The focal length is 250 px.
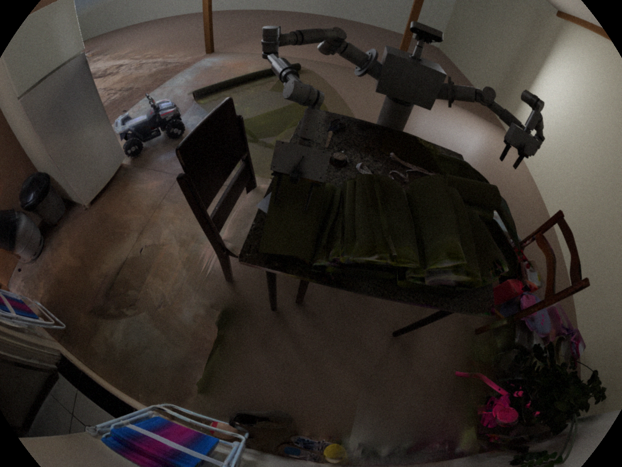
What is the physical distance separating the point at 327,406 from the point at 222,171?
1221mm

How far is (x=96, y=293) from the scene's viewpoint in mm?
1162

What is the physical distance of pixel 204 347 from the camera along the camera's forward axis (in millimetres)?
1147

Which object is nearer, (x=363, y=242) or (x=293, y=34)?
(x=363, y=242)

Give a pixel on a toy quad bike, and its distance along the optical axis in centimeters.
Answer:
(130, 131), 163.0 centimeters

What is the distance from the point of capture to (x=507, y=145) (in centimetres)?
75.4

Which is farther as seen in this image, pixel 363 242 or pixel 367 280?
pixel 367 280

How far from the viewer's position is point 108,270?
125.9 cm

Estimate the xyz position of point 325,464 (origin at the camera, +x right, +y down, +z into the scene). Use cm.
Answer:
(7.3, 117.3, 86.1)

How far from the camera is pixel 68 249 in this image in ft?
4.14

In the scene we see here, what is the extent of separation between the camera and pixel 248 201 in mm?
1118

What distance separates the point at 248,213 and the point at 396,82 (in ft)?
3.04

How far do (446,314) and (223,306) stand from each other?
44.37 inches

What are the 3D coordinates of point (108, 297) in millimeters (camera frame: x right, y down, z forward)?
(-1301, 414, 1168)

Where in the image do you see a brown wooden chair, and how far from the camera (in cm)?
[222,144], 80.6 cm

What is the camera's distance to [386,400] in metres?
1.09

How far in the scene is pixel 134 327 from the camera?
1118 mm

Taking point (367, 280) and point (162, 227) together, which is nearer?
point (367, 280)

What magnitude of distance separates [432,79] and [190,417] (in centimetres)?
205.0
